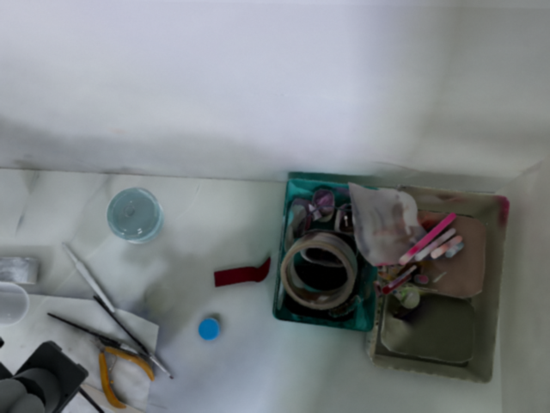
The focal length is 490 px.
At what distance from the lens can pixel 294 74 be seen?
1.374 feet

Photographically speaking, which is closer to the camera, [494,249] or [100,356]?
[494,249]

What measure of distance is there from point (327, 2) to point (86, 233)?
0.56 m

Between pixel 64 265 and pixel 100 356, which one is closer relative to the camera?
pixel 100 356

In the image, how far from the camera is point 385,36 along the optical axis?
0.35m

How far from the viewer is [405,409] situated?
649 mm

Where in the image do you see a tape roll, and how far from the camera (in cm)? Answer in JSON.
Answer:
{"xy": [328, 301], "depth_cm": 63.1}

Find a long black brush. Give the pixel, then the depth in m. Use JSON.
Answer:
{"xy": [115, 318], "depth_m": 0.699}

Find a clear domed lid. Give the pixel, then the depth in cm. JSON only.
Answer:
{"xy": [137, 207], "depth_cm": 68.5}

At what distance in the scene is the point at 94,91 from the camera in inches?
18.93

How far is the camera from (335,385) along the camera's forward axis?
66.2 cm

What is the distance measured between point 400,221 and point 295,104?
0.21 meters

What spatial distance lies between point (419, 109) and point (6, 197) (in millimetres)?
638

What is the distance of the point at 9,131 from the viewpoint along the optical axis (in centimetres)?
60.9

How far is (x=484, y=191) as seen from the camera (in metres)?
0.71

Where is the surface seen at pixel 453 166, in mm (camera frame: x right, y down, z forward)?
(225, -51, 615)

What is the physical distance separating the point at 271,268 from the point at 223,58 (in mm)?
372

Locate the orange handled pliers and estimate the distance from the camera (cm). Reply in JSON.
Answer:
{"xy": [103, 373], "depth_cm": 67.7}

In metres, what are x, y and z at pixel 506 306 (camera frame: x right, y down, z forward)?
(0.307, 0.133, 0.645)

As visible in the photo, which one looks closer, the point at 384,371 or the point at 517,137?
the point at 517,137

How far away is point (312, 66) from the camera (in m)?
0.40
